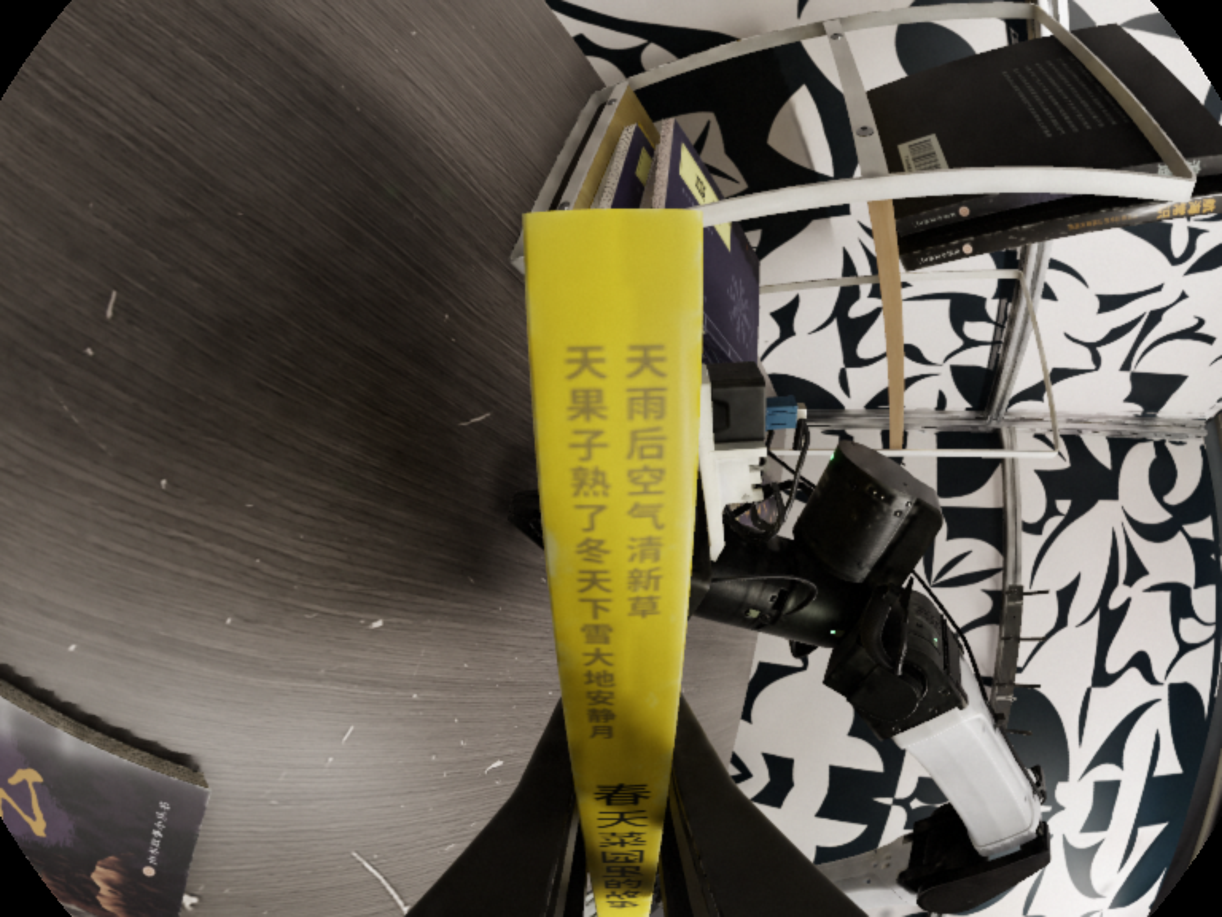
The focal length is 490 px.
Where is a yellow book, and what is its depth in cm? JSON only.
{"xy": [640, 381], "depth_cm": 3.4}
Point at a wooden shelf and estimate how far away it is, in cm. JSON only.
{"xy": [791, 198], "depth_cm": 17.6}
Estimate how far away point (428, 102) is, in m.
0.205
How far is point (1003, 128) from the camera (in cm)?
15.3
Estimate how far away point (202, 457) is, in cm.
13.6
